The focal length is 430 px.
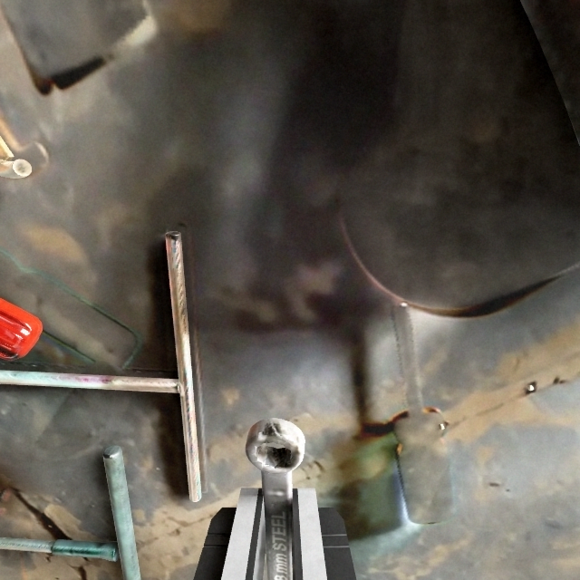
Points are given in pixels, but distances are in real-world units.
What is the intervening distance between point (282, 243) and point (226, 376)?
0.094 m

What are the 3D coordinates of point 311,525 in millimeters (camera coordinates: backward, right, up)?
(-106, 5, -58)

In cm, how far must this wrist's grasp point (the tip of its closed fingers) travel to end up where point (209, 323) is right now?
15.0

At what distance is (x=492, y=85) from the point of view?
0.200 m

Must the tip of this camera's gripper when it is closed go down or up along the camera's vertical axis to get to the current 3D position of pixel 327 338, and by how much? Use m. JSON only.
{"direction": "up", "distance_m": 0.039}

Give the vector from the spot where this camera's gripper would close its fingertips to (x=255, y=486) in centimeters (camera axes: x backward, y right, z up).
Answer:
(-18.2, -2.1, -7.0)

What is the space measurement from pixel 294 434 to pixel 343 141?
0.510 feet

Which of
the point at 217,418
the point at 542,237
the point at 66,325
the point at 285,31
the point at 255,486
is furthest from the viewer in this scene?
the point at 255,486

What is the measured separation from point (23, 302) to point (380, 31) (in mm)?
243

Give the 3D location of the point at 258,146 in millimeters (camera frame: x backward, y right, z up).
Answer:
(-215, -16, 72)

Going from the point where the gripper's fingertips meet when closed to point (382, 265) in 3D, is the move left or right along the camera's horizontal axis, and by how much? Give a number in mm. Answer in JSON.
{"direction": "right", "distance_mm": 55}

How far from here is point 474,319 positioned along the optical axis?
0.245 meters

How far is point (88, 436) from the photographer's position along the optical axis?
11.43 inches

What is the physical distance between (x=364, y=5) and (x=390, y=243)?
111 millimetres

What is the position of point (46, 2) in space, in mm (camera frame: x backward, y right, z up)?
(-196, -112, 132)

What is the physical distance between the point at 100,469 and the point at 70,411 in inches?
2.00

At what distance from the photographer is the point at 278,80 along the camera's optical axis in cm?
20.4

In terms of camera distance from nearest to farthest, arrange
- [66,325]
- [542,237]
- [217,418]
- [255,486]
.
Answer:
[542,237] → [66,325] → [217,418] → [255,486]

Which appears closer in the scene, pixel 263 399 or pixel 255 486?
pixel 263 399

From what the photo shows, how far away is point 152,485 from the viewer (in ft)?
0.998

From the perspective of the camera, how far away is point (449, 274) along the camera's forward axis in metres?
0.236

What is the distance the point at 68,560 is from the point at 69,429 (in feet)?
0.436

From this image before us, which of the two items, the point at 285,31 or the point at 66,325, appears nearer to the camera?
the point at 285,31

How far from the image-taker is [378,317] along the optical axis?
247 mm

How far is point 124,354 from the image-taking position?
0.869 ft

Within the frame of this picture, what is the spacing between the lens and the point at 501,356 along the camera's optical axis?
253 mm

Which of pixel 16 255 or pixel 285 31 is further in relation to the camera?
pixel 16 255
